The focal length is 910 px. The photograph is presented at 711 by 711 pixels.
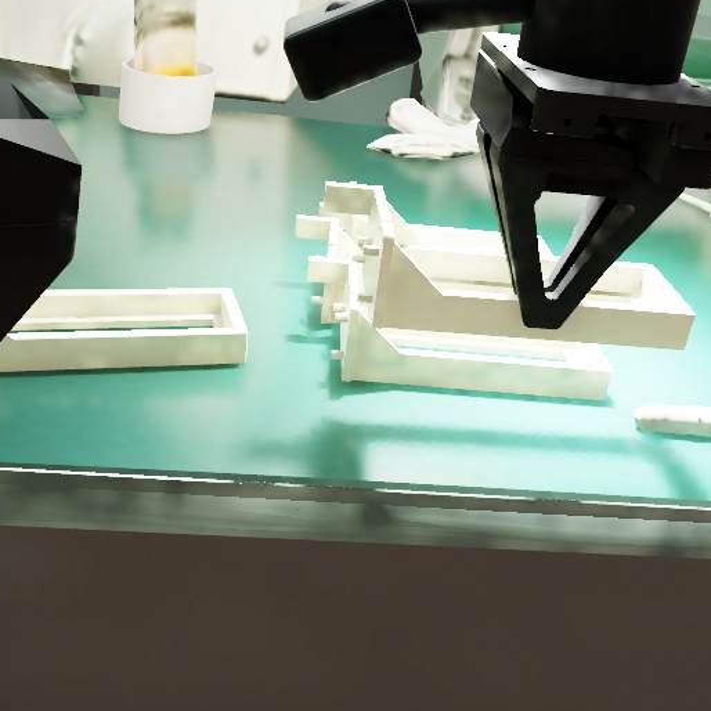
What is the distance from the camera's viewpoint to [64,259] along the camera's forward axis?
0.145 meters

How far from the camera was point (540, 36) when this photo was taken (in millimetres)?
300

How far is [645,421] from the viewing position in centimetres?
42.2

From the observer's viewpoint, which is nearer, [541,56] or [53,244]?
[53,244]

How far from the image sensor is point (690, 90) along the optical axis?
0.295m

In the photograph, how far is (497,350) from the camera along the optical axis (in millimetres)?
480

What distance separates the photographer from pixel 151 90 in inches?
30.45

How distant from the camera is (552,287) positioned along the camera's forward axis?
1.186 ft

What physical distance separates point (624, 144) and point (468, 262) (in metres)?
0.100

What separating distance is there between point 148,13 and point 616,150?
56.1cm

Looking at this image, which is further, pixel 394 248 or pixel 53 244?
pixel 394 248

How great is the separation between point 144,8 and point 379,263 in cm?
51.7

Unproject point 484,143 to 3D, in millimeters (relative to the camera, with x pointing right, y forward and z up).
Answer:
(48, 335, 79)

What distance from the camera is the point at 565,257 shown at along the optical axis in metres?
0.359

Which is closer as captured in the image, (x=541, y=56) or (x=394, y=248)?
(x=541, y=56)

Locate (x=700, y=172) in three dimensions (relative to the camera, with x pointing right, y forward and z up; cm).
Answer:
(11.1, 29.1, 5.9)

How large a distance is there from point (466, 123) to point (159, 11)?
0.293 m
